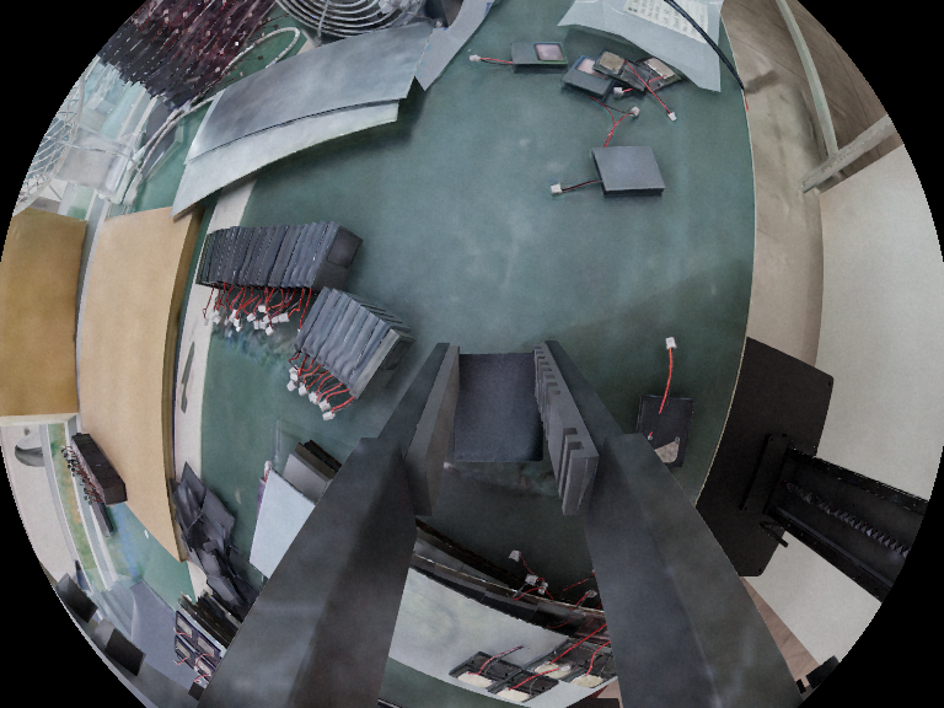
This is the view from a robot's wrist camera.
[request] side-to-side offset of the long grey plate near <296, 85> from fingertips
(in meters)
[reply] 0.128 metres left
[request] Before grasping the brown cardboard sheet near <146, 305>, does the gripper need to go left? Reply YES or NO.
[reply] YES
[request] Give the along-axis distance from the fingertip plane to the brown cardboard sheet near <146, 305>. (in meters)
[reply] ~0.072 metres
[request] How much more must the gripper move forward for its fingers to be level with the long grey plate near <296, 85>? (in meters)
[reply] ~0.098 metres
